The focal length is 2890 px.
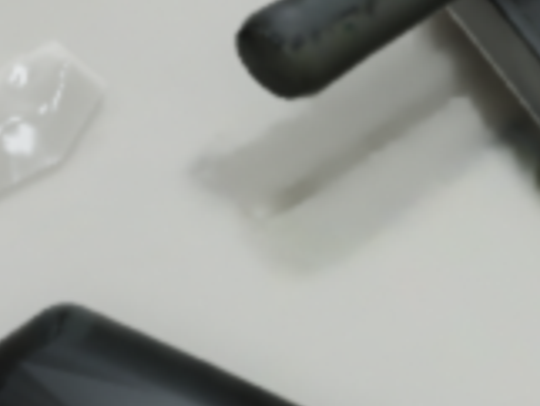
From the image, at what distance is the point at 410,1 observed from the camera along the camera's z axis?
2.098 feet

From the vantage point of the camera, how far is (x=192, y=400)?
578mm

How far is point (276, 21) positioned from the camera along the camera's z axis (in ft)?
2.062

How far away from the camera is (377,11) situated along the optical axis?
635 mm
